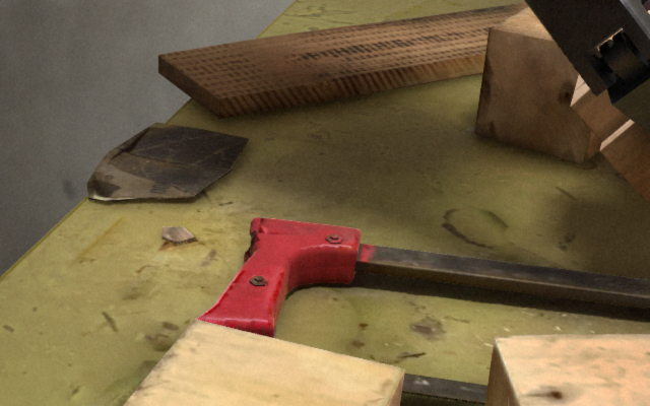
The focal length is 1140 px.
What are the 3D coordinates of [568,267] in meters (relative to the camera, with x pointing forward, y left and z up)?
(0.620, -0.132, -0.035)

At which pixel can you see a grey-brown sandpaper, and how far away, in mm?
(149, 155), 705 mm

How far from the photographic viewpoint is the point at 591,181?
718 millimetres

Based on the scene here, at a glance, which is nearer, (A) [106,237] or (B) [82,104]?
(A) [106,237]

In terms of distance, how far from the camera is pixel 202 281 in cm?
58.3

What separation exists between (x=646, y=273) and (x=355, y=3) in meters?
0.473

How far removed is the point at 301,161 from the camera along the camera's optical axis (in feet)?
2.351

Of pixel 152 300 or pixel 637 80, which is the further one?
pixel 152 300

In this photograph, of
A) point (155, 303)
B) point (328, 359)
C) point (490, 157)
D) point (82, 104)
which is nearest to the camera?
point (328, 359)

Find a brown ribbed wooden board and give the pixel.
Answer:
(297, 80)

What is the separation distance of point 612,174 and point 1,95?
0.841 metres

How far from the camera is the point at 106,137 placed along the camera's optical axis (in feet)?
4.361

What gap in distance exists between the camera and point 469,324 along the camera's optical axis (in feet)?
1.849

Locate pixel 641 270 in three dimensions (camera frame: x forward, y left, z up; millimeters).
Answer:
(622, -172, -37)

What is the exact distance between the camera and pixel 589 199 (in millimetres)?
695

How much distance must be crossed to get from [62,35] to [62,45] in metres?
0.012

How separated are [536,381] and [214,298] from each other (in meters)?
0.217

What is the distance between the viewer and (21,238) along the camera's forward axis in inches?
56.22

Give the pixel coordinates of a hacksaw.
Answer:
[243, 308]

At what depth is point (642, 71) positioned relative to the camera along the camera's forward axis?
513 mm
